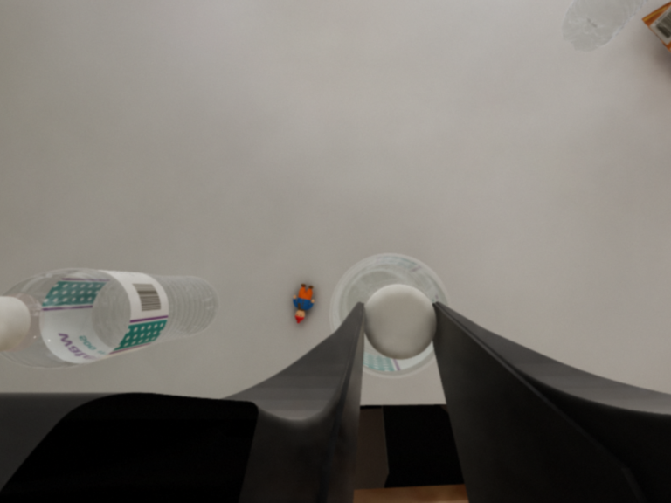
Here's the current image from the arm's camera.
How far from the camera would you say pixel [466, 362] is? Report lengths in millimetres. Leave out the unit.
81
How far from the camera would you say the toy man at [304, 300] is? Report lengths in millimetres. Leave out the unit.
344
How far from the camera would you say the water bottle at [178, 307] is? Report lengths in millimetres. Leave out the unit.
284
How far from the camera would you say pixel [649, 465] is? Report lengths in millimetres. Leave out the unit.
30
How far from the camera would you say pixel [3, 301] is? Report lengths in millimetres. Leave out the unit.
179
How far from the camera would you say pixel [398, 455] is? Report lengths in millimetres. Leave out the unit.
551
